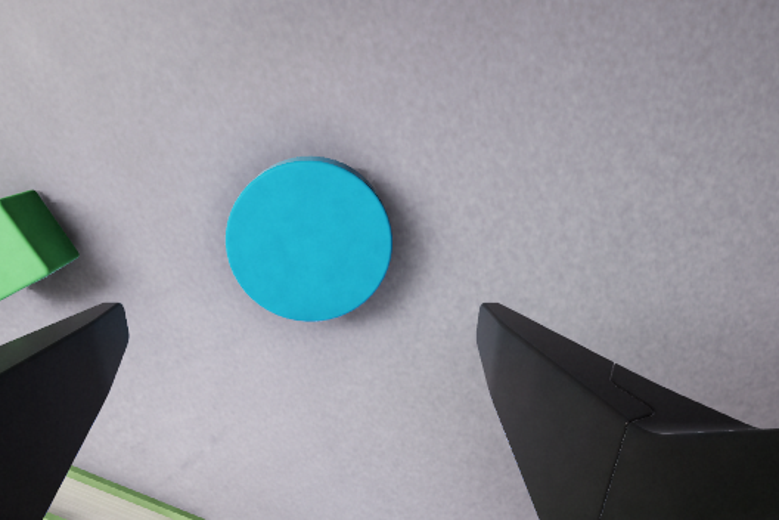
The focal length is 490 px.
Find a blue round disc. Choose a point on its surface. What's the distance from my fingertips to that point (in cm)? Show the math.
Where the fingertips would meet: at (302, 323), depth ≈ 11.7 cm
Blue round disc: at (307, 272), depth ≈ 15.9 cm
Ahead = object depth − fingertip depth = 15.9 − 11.7 = 4.2 cm
Right of the fingertips ≈ -0.1 cm
Down from the fingertips ≈ -1.0 cm
Distance = √(ahead² + right² + down²) = √(4.2² + (-0.1)² + (-1.0)²) = 4.3 cm
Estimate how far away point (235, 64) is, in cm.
15.5
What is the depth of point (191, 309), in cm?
18.0
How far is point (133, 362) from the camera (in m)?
0.187
